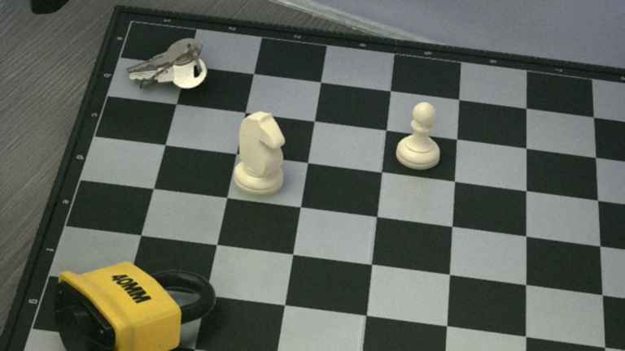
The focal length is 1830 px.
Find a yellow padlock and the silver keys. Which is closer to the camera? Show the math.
Yellow padlock: pixel (98, 304), depth ≈ 75.4 cm
Silver keys: pixel (182, 66), depth ≈ 93.5 cm
Compare the depths: 75.4 < 93.5
Closer to the camera: yellow padlock
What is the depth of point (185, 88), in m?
0.931
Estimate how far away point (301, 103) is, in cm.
93.5
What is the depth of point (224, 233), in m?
0.846
